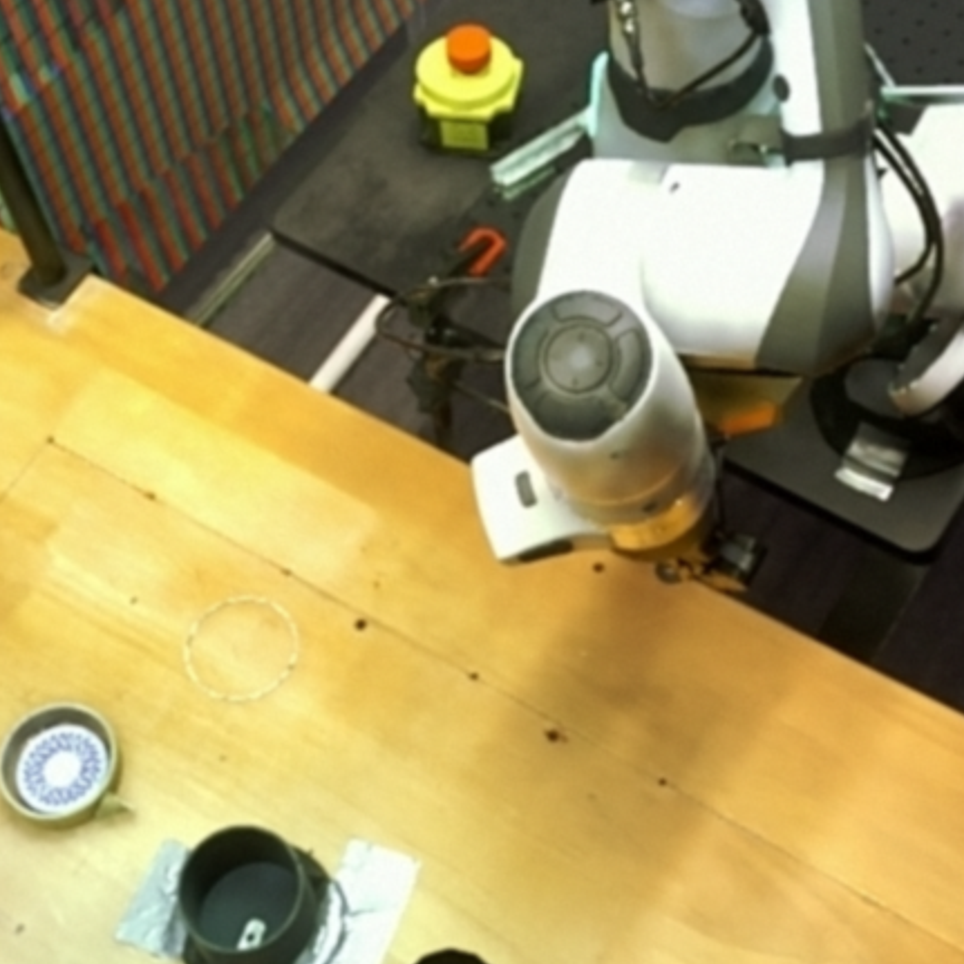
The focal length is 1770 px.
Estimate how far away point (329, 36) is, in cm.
248.2
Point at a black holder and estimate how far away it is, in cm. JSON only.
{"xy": [273, 871], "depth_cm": 115.1}
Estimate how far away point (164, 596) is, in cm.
128.1
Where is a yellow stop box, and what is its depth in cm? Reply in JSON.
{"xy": [488, 86], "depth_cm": 146.2}
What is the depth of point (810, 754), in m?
1.160
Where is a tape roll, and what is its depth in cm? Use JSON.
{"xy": [81, 815], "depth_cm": 117.5}
